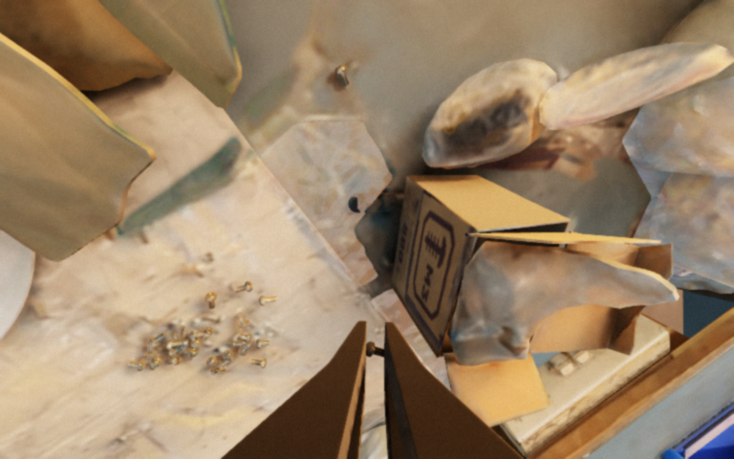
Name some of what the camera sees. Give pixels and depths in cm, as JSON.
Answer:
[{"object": "small cardboard box", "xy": [483, 293], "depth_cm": 11.7}]

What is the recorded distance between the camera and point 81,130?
0.075 meters

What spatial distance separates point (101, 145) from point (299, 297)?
11.2 centimetres

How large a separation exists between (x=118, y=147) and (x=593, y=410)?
0.508 m

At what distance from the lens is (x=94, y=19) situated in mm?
93

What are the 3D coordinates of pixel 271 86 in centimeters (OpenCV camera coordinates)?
(-4.0, -6.1, 13.2)

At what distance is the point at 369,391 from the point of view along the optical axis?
0.210 m

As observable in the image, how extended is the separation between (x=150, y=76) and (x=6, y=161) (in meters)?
0.057

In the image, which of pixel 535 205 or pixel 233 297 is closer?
pixel 535 205

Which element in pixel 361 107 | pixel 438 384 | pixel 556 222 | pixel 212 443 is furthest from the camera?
pixel 212 443

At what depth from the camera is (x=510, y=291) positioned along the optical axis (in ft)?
0.366

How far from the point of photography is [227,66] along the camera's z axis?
98 mm

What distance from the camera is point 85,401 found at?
0.154 m

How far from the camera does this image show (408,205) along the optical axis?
162 mm

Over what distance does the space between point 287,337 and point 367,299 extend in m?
0.050

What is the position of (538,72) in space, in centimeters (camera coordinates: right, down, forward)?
(7.6, -7.0, 13.9)

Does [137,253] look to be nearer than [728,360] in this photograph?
Yes

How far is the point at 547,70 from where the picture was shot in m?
0.143
